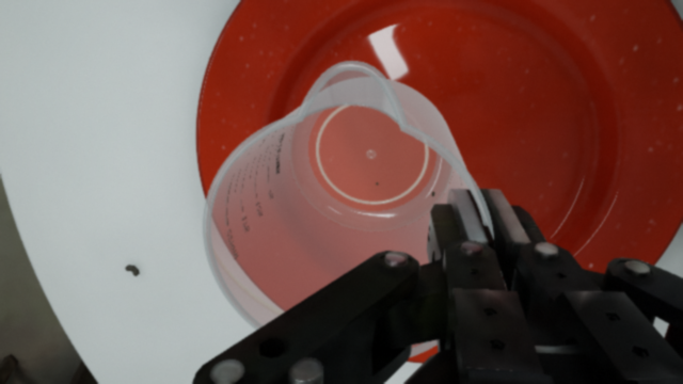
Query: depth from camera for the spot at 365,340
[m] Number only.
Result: 0.108
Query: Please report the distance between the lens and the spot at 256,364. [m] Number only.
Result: 0.090
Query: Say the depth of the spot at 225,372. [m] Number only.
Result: 0.087
